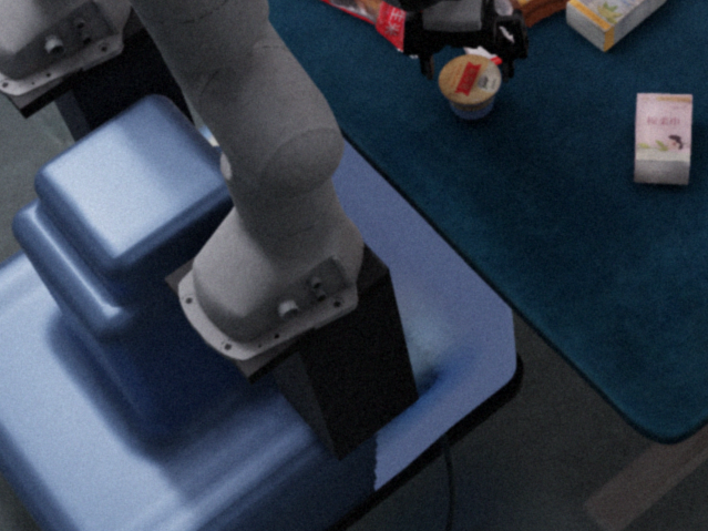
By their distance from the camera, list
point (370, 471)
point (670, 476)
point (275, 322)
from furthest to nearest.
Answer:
1. point (670, 476)
2. point (370, 471)
3. point (275, 322)

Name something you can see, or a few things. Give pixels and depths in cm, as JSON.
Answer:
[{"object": "round tapered container", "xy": [476, 92], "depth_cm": 185.1}]

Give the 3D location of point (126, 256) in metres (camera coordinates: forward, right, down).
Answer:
(1.864, -0.273, -0.011)

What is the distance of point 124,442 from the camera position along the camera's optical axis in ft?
7.099

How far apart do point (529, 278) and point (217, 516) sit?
0.593 meters

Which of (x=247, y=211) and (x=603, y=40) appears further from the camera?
(x=603, y=40)

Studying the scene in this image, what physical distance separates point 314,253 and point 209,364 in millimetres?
449

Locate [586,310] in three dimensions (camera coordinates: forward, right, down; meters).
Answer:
(1.741, 0.266, 0.052)

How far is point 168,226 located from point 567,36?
21.89 inches

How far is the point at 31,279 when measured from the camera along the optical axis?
2313 mm

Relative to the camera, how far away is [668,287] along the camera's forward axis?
5.715 feet

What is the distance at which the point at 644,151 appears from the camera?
177.7 centimetres

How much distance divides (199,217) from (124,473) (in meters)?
0.448

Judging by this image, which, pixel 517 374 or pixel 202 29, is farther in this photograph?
pixel 517 374

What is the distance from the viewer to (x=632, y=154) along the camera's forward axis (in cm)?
183.7

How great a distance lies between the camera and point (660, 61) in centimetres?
189.9

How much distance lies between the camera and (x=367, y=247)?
5.984 feet

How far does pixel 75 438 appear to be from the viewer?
7.147ft
